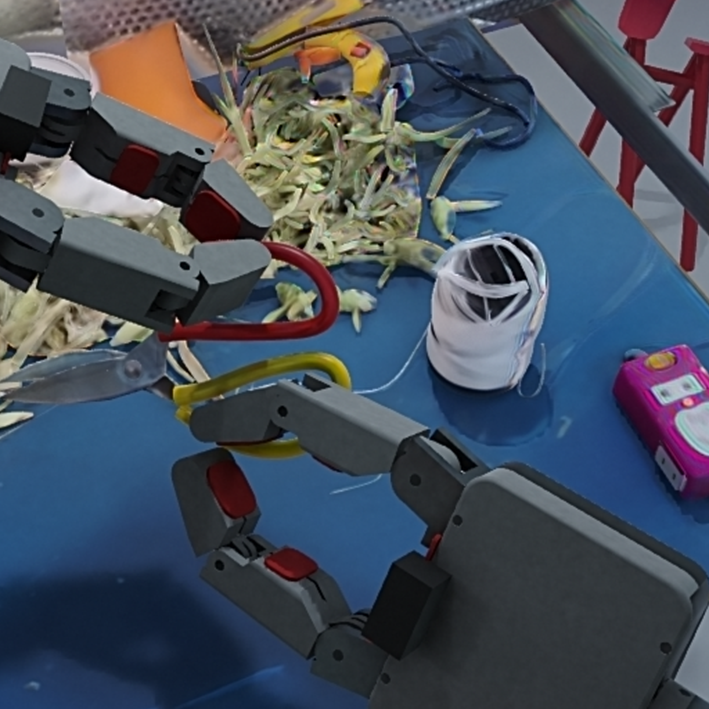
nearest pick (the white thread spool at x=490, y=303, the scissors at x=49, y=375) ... the scissors
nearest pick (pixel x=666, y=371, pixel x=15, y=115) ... pixel x=15, y=115
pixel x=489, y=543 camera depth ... 63.6 cm
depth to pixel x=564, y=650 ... 62.6 cm
